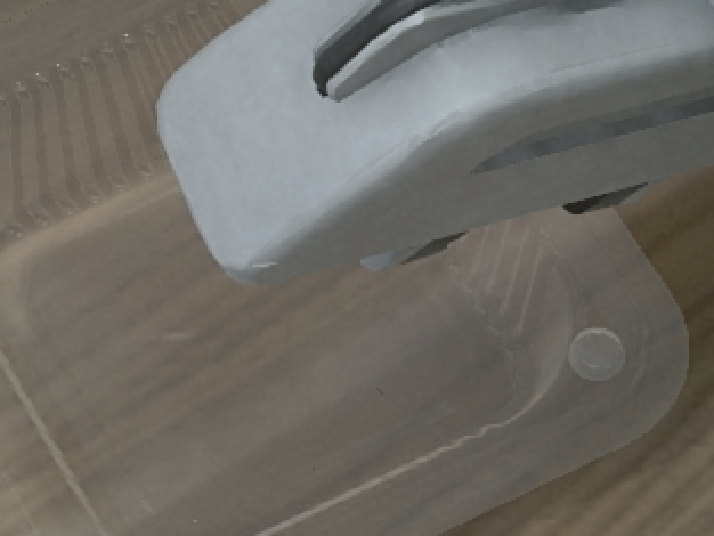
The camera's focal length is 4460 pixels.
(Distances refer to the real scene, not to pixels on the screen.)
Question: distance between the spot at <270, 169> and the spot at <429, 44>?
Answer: 39 mm

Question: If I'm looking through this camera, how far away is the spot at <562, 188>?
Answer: 742 mm

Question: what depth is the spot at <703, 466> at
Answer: 891 mm

